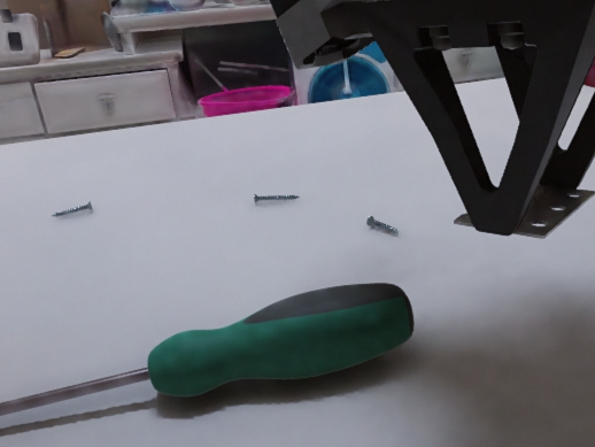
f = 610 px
depth to the hinge at (545, 202) - 9 inches.
dist the hinge at (545, 202) to the green screwdriver at (379, 316) - 3 inches.
farther object (the green screwdriver at (379, 316) | pixel (362, 149)) - Pixel (362, 149).
pixel (578, 386) depth from viewpoint - 9 inches.
